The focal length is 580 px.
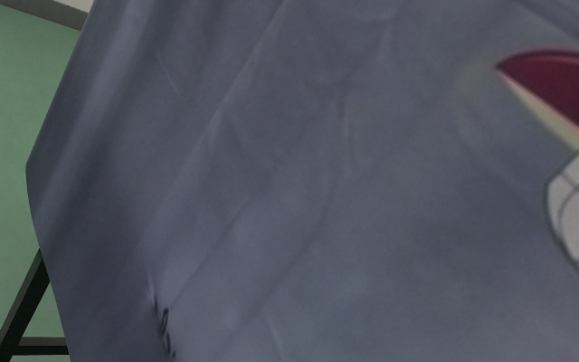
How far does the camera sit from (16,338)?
1.05 metres

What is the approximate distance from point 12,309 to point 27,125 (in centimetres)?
96.4

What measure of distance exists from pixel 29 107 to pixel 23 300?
109.9 centimetres

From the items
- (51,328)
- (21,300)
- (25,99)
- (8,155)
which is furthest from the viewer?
(25,99)

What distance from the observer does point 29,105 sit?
75.77 inches

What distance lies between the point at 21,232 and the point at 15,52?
36.45 inches

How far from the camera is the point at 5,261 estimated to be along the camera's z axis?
4.585 feet

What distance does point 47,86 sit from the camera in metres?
2.07

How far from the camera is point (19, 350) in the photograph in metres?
1.09

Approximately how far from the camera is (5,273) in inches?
53.93

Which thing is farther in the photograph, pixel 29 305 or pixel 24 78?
pixel 24 78

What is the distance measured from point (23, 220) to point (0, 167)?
20.7cm

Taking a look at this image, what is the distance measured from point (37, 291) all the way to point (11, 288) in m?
0.42

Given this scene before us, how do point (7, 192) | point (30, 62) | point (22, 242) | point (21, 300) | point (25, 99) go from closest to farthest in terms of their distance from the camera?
point (21, 300) < point (22, 242) < point (7, 192) < point (25, 99) < point (30, 62)

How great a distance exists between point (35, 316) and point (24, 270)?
138 millimetres

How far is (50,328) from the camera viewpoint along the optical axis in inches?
51.98

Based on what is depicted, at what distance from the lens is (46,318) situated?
133.7 cm

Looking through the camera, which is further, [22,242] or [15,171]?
[15,171]

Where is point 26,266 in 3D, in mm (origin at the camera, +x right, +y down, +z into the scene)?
(-642, 209, 1418)

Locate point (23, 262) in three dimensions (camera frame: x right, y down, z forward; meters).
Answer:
(-0.650, 0.200, 1.422)

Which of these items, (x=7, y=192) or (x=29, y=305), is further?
(x=7, y=192)

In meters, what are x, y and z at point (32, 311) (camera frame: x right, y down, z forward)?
(-0.454, 0.230, 1.024)

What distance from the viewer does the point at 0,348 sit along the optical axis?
3.470 ft
